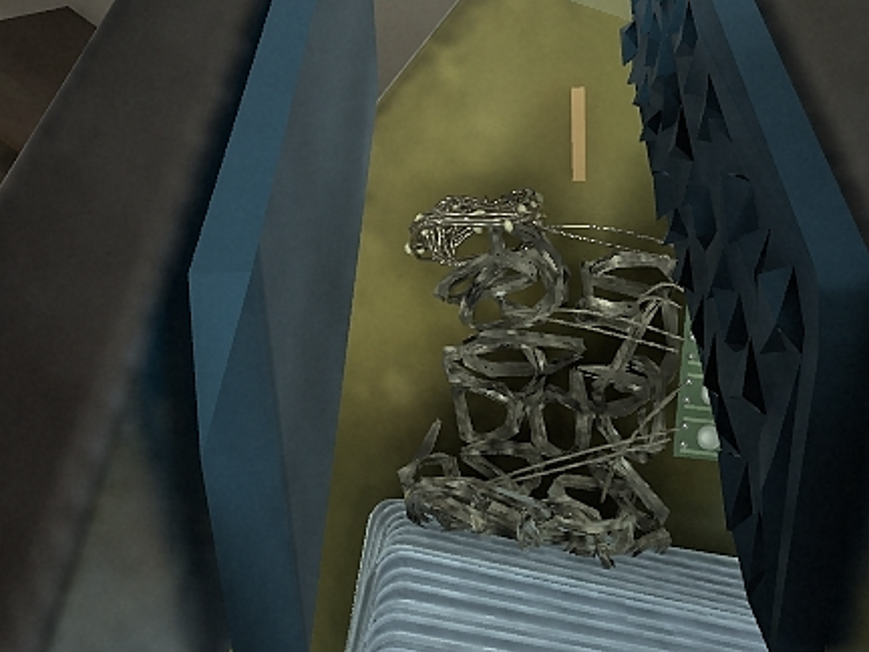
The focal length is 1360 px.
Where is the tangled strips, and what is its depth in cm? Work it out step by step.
Position in the image: (459, 510)
Opposite edges: (537, 547), (601, 257)
Size in the image = √((601 − 537)² + (547 − 257)²) = 297 px
Actual size ≈ 6.4 cm
Distance = focal length × actual size ÷ size in the image = 1360 × 6.4 ÷ 297 = 29.3 cm
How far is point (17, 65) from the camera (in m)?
0.80
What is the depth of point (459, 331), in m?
0.31
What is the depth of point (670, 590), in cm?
29.8
